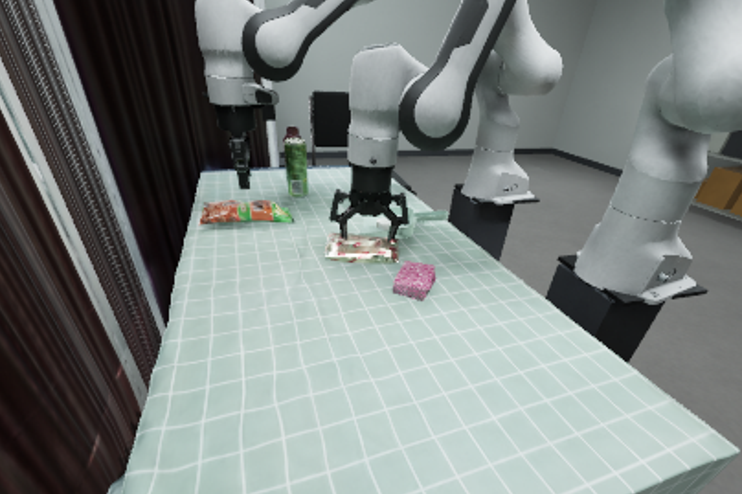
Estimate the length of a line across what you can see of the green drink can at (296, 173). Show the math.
True span: about 15.4 cm
Edge pixels: (294, 137), (298, 197)
Apparent span = sqrt((298 - 294)^2 + (197 - 137)^2) = 60 px
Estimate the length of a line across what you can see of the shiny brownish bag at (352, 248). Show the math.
True span: about 14.1 cm
Edge pixels: (326, 246), (398, 252)
Apparent span = sqrt((398 - 326)^2 + (252 - 246)^2) = 72 px
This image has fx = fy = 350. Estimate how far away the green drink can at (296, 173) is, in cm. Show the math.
Distance from the camera = focal length * true span / apparent span = 350 * 15.4 / 60 = 89.8 cm
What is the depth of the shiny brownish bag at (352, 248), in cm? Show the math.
Distance from the camera = focal length * true span / apparent span = 350 * 14.1 / 72 = 68.5 cm
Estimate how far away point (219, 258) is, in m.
0.674
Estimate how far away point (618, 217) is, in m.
0.614
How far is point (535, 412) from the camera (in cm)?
41.3
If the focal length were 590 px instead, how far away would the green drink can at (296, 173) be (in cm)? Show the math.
Distance from the camera = focal length * true span / apparent span = 590 * 15.4 / 60 = 151.4 cm
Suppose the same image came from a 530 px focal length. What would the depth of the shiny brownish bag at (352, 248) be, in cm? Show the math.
Distance from the camera = focal length * true span / apparent span = 530 * 14.1 / 72 = 103.8 cm
